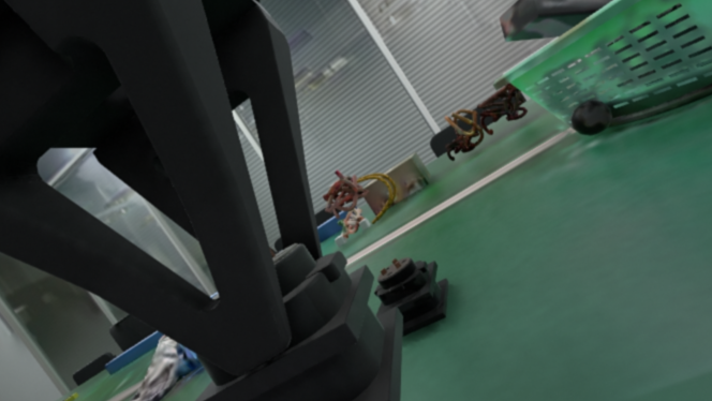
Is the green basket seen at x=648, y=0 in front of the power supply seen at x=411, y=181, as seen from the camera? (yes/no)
Yes.
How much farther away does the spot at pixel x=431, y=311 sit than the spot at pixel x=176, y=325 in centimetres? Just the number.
18
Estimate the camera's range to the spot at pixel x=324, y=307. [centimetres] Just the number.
8
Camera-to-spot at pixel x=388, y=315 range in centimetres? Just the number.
11
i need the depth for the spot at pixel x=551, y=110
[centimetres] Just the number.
47
